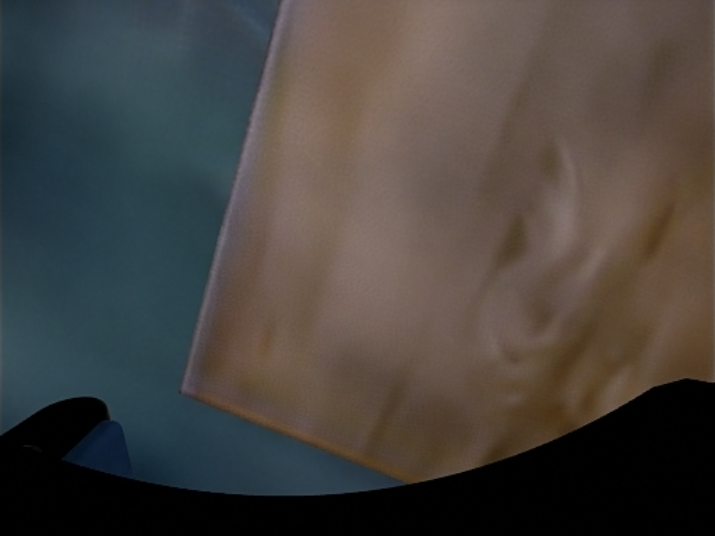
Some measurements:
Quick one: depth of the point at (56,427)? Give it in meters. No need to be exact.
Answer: 0.13 m
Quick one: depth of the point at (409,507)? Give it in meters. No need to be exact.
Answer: 0.02 m
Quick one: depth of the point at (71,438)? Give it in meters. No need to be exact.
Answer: 0.13 m
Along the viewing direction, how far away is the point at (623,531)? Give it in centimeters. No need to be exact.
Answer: 2 cm
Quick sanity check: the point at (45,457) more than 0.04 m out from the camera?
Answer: no
